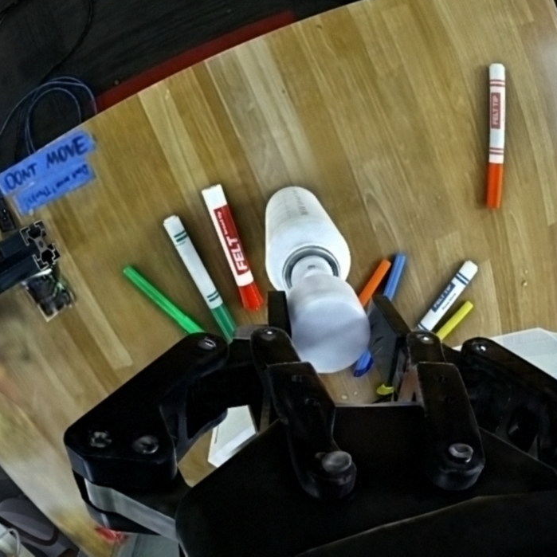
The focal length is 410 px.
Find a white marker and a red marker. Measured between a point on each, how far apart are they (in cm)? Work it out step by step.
White marker: pixel (470, 271), depth ≈ 36.0 cm
Red marker: pixel (222, 213), depth ≈ 35.0 cm
Offset across the image ≈ 24.3 cm
Depth offset = 36.0 − 35.0 = 1.0 cm
Straight-line distance = √(offset across the image² + depth offset²) = √(24.3² + 1.0²) = 24.3 cm
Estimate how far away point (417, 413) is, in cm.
8.9
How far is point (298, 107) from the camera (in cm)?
33.7
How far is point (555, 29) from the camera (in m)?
0.30
